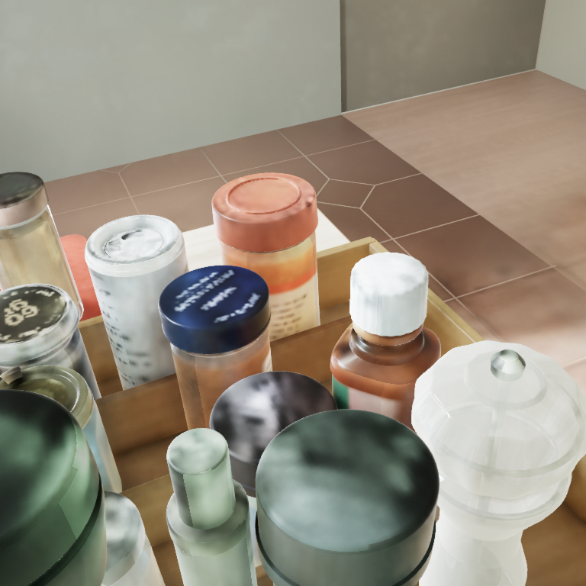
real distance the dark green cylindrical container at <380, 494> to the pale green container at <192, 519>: 5.2 cm
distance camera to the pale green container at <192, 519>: 19.0 cm
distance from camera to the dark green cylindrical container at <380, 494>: 18.4 cm
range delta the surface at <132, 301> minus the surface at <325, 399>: 6.6 cm
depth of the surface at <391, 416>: 26.7 cm
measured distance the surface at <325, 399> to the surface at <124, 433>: 14.7 cm
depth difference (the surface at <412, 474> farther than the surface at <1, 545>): 5.7 cm
